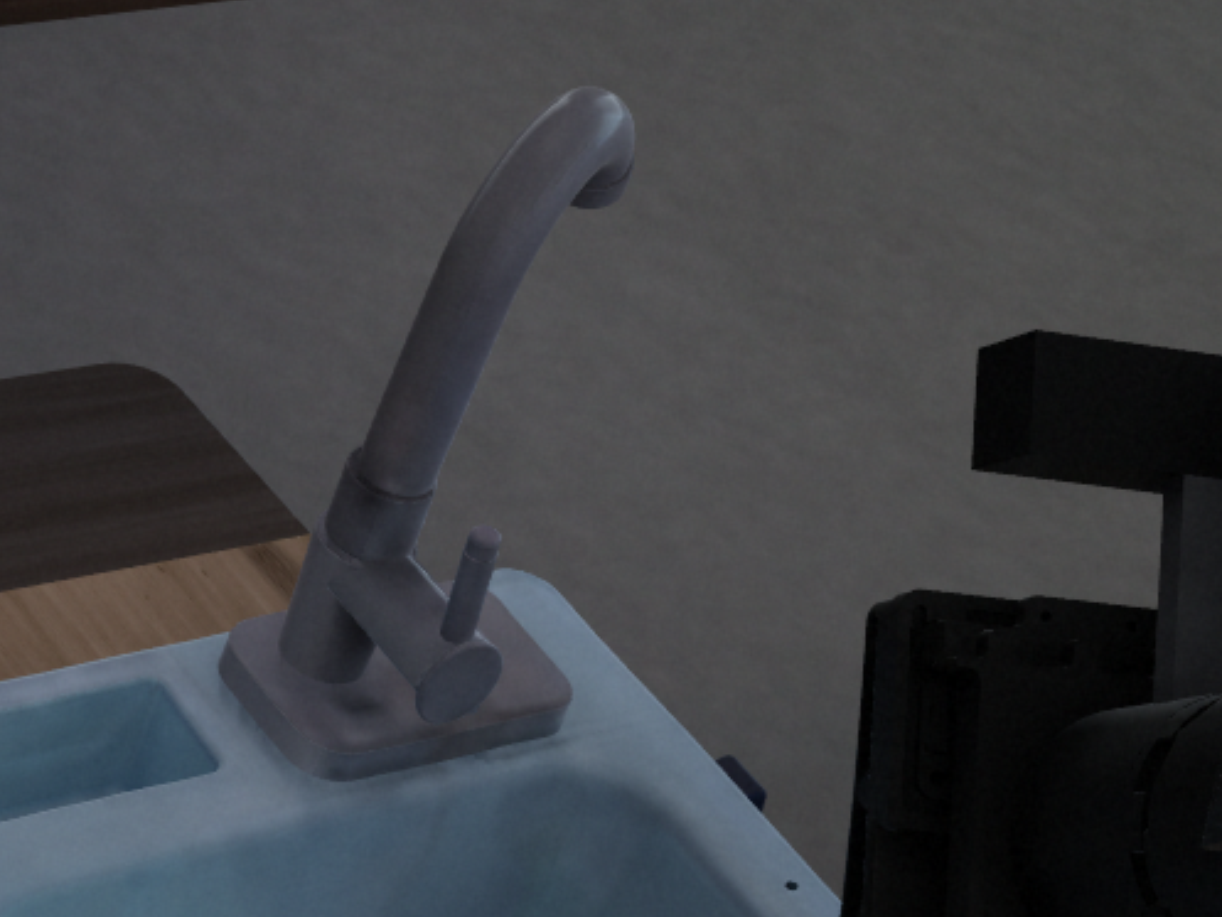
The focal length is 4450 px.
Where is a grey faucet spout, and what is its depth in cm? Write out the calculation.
Position in the image: (399, 485)
Endpoints: (339, 547), (609, 92)
Apparent size = √((609 − 339)² + (547 − 92)²) = 529 px
True size ≈ 12.9 cm
Depth = focal length × true size ÷ apparent size = 4450 × 12.9 ÷ 529 = 108.5 cm
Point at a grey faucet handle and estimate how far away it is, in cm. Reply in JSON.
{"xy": [475, 569], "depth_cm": 106.6}
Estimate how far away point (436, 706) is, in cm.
109.1
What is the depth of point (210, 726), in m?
1.116
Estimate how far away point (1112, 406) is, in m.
0.887
